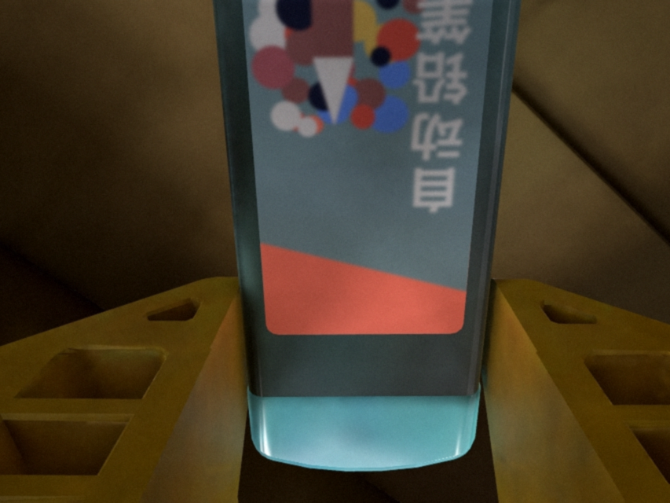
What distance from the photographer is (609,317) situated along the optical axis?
0.081 m

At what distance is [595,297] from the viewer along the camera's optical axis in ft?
0.736

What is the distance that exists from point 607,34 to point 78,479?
16.9 cm

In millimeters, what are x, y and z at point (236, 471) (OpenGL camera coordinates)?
(-12, -27, -93)

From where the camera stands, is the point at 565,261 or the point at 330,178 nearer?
the point at 330,178

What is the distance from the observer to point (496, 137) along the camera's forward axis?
3.11 inches

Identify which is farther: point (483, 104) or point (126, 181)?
point (126, 181)

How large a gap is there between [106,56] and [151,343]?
0.455 ft

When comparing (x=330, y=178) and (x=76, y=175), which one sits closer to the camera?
(x=330, y=178)

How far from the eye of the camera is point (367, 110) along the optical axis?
3.04 inches

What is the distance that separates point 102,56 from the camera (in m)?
0.194

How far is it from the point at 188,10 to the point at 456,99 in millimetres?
127

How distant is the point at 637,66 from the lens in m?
0.186

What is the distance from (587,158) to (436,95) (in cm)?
13.9

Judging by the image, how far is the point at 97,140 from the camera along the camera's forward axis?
0.209 meters

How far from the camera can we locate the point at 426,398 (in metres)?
0.097

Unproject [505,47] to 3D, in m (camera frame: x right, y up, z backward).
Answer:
(0.017, 0.020, -0.074)
